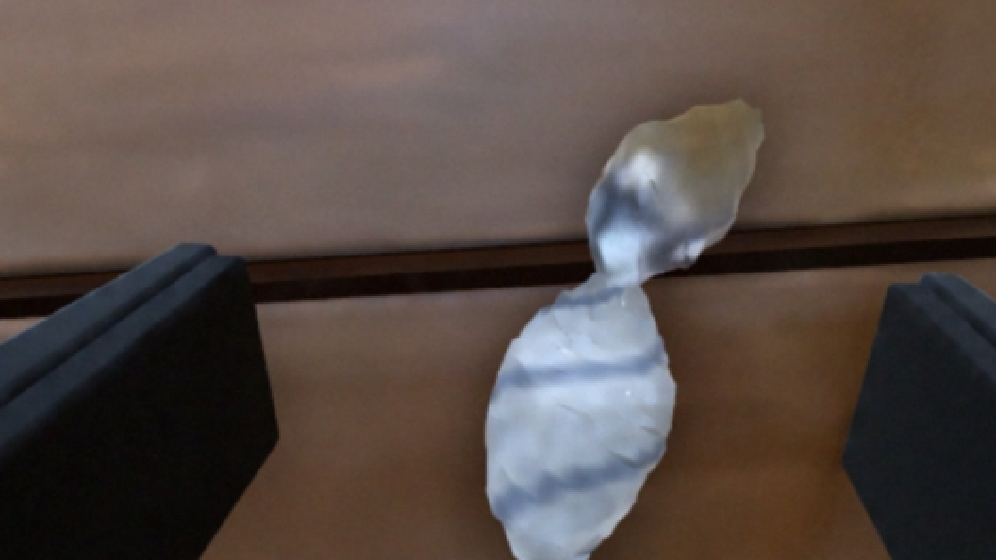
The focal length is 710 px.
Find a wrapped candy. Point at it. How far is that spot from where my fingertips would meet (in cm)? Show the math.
Where the fingertips would meet: pixel (562, 365), depth ≈ 7.6 cm
Wrapped candy: pixel (593, 357), depth ≈ 9.0 cm
Ahead = object depth − fingertip depth = 9.0 − 7.6 = 1.4 cm
Right of the fingertips ≈ 0.4 cm
Down from the fingertips ≈ -0.1 cm
Total distance = √(ahead² + right² + down²) = √(1.4² + 0.4² + (-0.1)²) = 1.5 cm
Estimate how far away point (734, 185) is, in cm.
9.0
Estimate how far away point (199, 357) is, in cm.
6.3
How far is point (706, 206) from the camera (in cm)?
8.7
